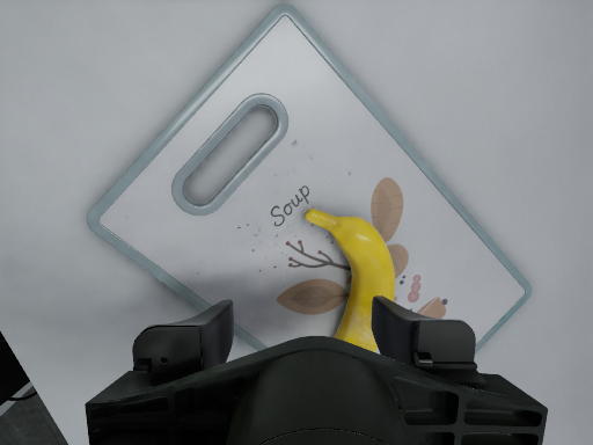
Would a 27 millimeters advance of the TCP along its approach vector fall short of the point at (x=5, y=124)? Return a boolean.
true
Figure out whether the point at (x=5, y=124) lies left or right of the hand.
For the point at (x=5, y=124), it's left.
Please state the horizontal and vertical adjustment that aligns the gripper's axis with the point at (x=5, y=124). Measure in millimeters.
Shift 207 millimeters to the left and 114 millimeters up.
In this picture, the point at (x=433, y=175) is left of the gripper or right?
I'm going with right.
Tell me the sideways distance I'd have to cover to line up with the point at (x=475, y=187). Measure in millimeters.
Estimate: 166 millimeters to the right.
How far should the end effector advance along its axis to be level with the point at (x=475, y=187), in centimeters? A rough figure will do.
14 centimeters more.
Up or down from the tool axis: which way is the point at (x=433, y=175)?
It's up in the gripper's frame.
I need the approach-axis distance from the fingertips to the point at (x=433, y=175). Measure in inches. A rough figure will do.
Something like 5 inches.
